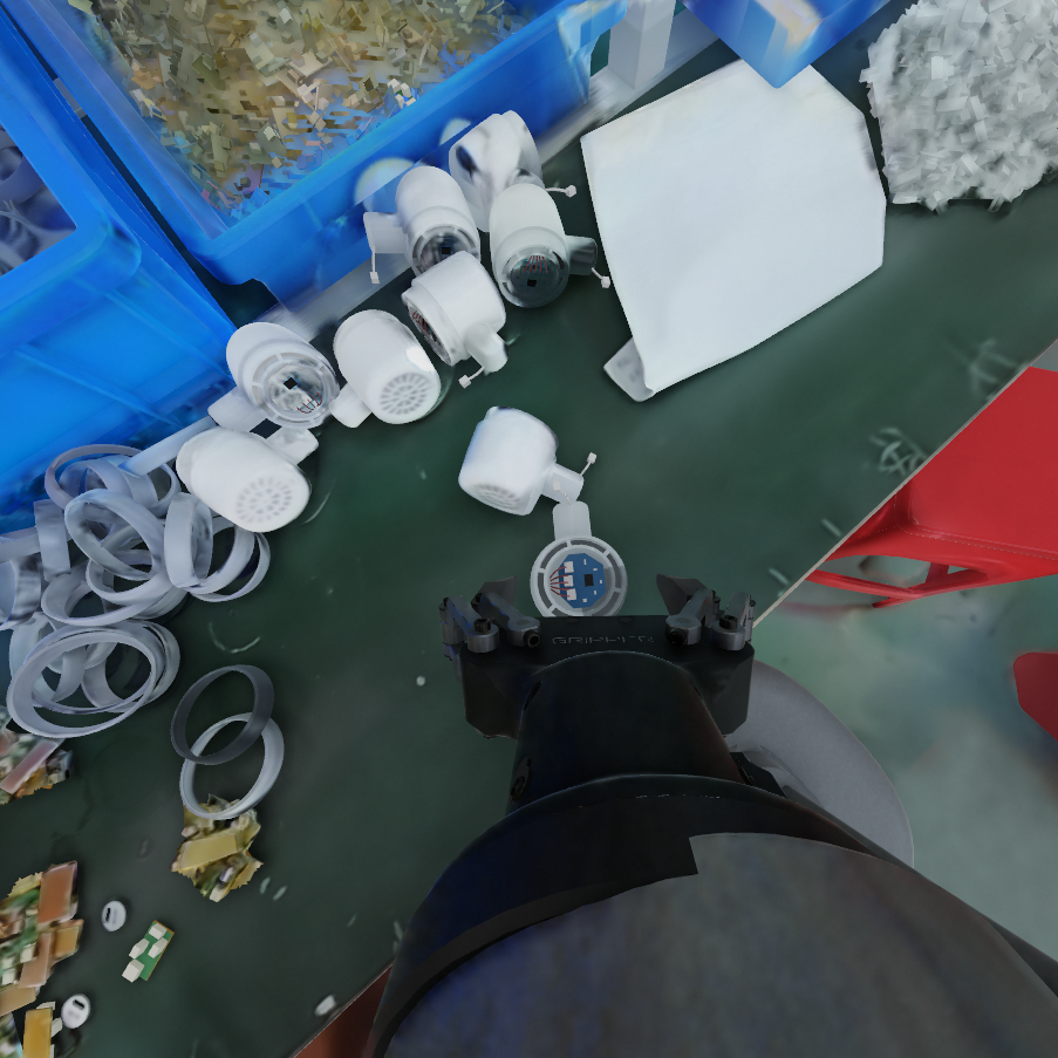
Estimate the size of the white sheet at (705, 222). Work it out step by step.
True size ≈ 26.0 cm
Opposite edges: (609, 270), (870, 141)
Apparent size = sqrt((870 - 609)^2 + (270 - 141)^2) = 291 px
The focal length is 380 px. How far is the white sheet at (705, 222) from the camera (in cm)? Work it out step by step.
Depth = focal length * true size / apparent size = 380 * 26.0 / 291 = 34.0 cm
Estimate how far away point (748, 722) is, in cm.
69.7
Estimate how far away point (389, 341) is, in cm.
25.6
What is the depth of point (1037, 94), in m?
0.30
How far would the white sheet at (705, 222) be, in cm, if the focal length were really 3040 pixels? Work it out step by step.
Depth = focal length * true size / apparent size = 3040 * 26.0 / 291 = 271.6 cm
